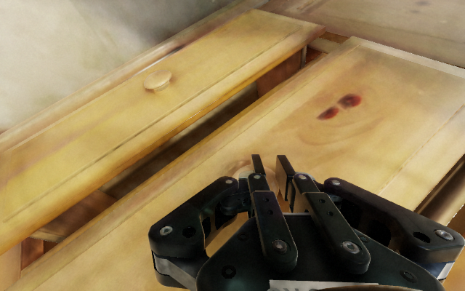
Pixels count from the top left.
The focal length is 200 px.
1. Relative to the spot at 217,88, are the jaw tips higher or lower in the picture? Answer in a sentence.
The jaw tips are lower in the picture.
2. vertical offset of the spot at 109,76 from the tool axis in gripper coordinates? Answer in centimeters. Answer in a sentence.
For the arm to point straight at the spot at 109,76, its up/down shift in the gripper's own frame is 6.5 centimeters up.
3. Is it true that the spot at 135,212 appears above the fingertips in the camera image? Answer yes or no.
No.
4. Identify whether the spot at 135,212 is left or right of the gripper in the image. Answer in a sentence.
Measured against the claw, the spot at 135,212 lies left.
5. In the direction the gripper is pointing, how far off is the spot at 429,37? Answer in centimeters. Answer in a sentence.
Along the tool axis, the spot at 429,37 sits beyond the tool tip by 19.0 centimeters.
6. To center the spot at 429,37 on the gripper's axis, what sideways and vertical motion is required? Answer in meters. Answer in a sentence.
Aligning the claw with the spot at 429,37 in the end effector's frame takes 0.267 meters to the right and 0.124 meters up.
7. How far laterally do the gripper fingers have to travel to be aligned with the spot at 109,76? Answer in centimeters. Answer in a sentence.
The arm's lateral step to align the jaws with the spot at 109,76 is 29.7 centimeters to the left.
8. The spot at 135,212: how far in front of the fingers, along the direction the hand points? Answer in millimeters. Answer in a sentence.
Depth-wise, along the approach, the spot at 135,212 lies in front of the fingers by 9 millimeters.
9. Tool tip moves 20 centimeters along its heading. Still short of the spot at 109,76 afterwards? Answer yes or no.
Yes
